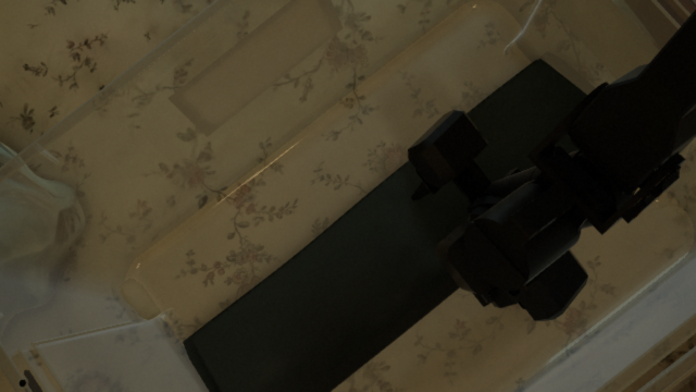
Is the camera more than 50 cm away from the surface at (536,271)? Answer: Yes.
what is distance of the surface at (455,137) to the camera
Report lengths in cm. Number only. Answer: 79.9
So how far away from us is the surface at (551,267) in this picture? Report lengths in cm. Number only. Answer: 81.8
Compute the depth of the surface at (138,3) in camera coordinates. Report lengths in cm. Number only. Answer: 99.2
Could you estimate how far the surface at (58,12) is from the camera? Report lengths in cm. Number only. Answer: 100.1
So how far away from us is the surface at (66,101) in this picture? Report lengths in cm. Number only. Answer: 97.9
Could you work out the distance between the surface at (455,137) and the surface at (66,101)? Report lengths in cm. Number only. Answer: 40.9
